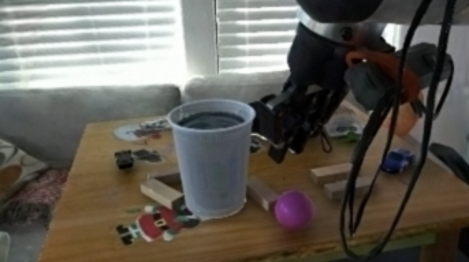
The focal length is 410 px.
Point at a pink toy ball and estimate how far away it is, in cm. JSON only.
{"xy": [291, 205], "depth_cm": 50.6}
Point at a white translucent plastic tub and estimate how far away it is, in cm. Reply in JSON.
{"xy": [216, 187], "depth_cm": 53.3}
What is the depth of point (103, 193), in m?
0.628
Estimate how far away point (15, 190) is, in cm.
153.4
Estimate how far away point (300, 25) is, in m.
0.410
